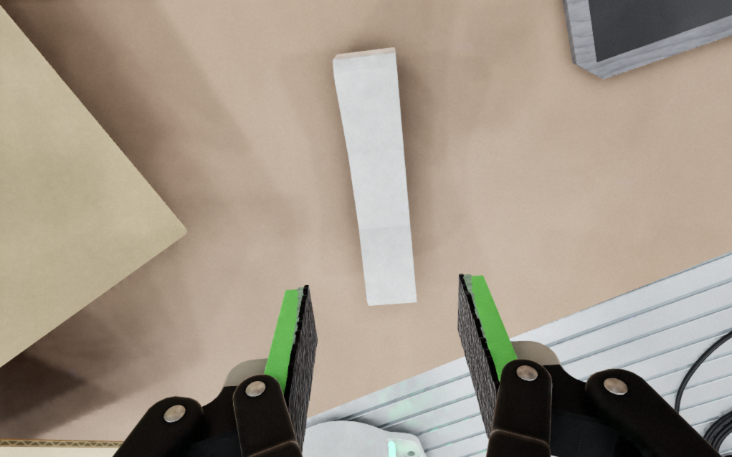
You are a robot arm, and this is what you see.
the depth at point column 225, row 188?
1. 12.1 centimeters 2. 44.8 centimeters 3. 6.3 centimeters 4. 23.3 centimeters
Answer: 4
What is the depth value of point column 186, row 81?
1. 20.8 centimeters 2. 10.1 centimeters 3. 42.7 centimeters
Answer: 1
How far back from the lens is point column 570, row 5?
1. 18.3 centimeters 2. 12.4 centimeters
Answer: 1
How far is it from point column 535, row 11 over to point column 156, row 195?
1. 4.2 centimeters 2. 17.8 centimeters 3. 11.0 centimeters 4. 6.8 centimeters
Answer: 2
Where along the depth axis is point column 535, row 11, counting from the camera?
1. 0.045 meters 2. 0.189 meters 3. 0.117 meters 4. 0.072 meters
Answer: 2
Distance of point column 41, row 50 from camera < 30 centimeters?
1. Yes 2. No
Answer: 1
